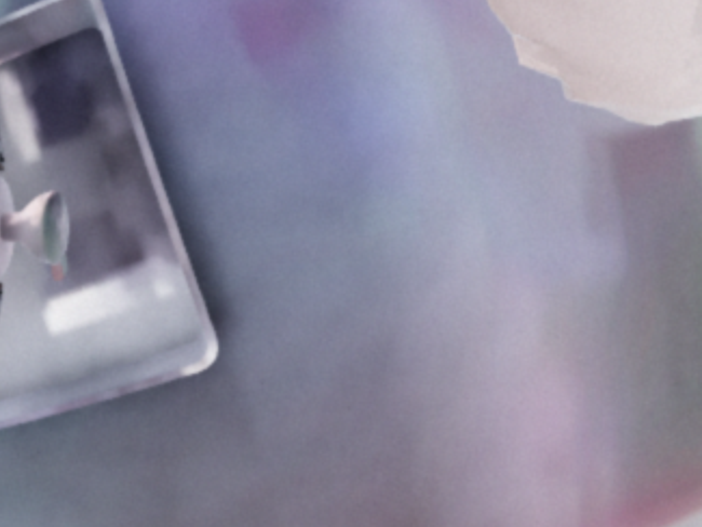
Query: Along the viewing direction, how far away is the spot at <27, 104>?
Result: 21.6 cm
Query: the camera and the spot at <16, 152> more than 27 cm apart?
Result: no
Query: What distance separates the spot at <165, 331> from the camera?
Result: 22.8 cm
Query: Give the 3D distance separating the spot at <27, 104> and the spot at <16, 152>.
Result: 1.9 cm
Query: how far apart the spot at <72, 50> and the spot at <42, 147>
Result: 4.0 cm
Query: So how far away from us is the spot at <42, 147> in this picture?
Result: 21.8 cm
